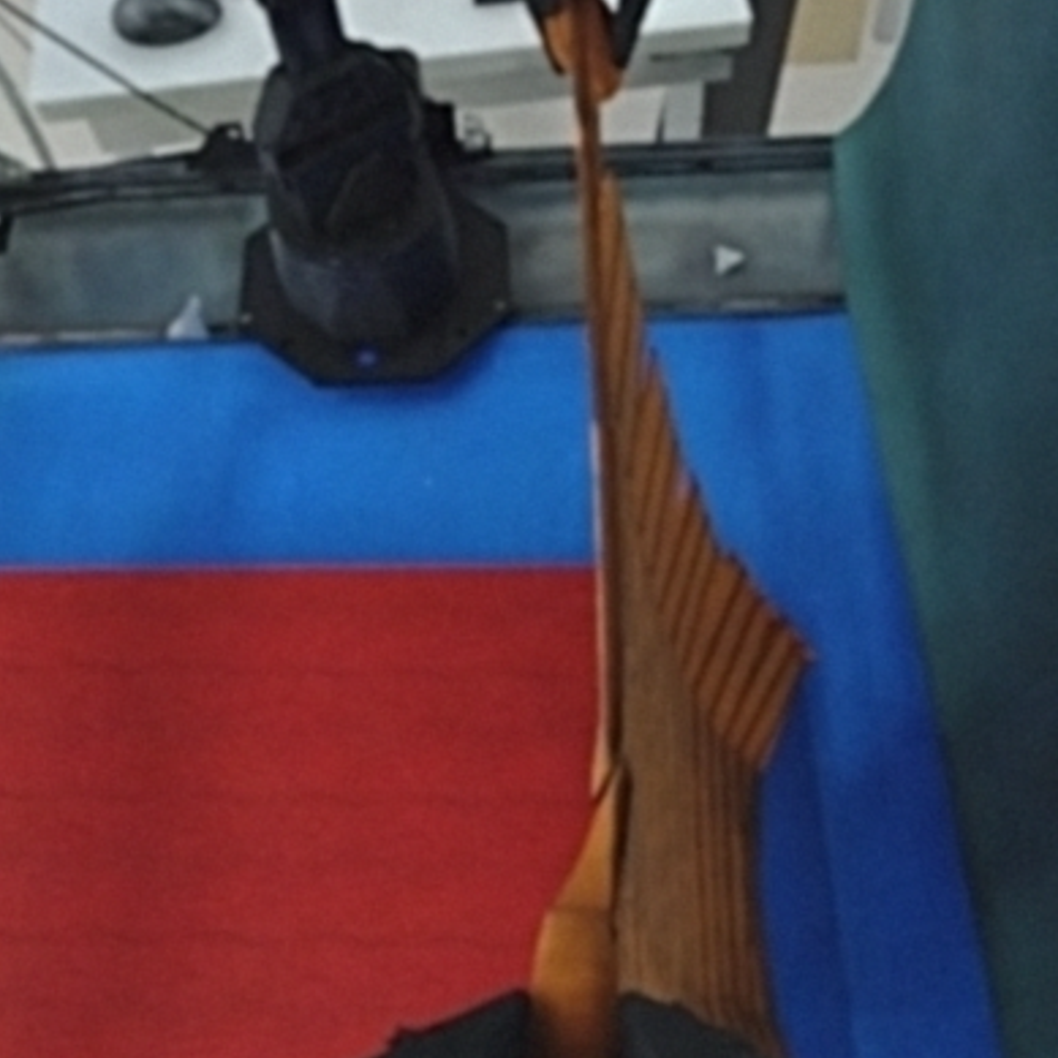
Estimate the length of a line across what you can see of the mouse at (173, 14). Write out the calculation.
Real span ≈ 9.5 cm
Opposite edges: (112, 14), (222, 14)
Span in pixels = 222 − 112 = 110 px
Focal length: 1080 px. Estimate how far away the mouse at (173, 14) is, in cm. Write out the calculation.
Distance = focal length × real span ÷ span in pixels = 1080 × 9.5 ÷ 110 = 93.3 cm
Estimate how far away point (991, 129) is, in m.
0.645
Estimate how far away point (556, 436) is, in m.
0.811
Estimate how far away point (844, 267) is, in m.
0.844
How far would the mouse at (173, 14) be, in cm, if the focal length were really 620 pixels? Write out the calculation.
Distance = focal length × real span ÷ span in pixels = 620 × 9.5 ÷ 110 = 53.5 cm
